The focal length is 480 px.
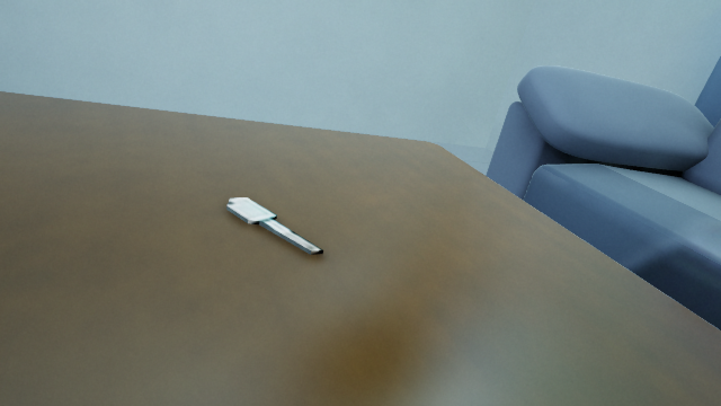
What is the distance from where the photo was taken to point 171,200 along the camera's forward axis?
0.348 metres

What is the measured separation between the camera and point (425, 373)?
0.782 feet

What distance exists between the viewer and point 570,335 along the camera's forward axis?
0.989 feet

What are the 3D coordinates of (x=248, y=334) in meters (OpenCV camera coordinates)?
(-0.055, 0.065, 0.236)

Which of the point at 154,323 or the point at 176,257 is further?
the point at 176,257

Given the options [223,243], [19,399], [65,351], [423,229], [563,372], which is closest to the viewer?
[19,399]

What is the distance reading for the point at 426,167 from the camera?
0.574 m

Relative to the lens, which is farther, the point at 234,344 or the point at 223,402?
the point at 234,344

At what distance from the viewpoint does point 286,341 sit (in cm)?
23.8

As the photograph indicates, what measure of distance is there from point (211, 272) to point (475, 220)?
0.855 ft

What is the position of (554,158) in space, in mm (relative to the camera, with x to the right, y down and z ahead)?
(491, -112, 1212)

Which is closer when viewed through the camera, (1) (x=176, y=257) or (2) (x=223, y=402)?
(2) (x=223, y=402)

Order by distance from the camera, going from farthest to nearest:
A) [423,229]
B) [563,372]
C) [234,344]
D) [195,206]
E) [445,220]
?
[445,220] > [423,229] > [195,206] > [563,372] > [234,344]

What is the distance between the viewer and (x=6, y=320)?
209mm

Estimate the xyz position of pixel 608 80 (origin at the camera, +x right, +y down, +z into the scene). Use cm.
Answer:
(67.5, -33.2, 130.4)

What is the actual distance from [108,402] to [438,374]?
14.7 cm

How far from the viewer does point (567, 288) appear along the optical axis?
36.2 cm

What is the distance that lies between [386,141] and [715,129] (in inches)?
45.82

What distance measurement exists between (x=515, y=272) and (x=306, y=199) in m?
0.177

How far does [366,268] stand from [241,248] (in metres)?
0.083

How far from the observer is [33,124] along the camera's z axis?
420 millimetres

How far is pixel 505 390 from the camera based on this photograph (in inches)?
9.46

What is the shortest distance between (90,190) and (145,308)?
0.467ft
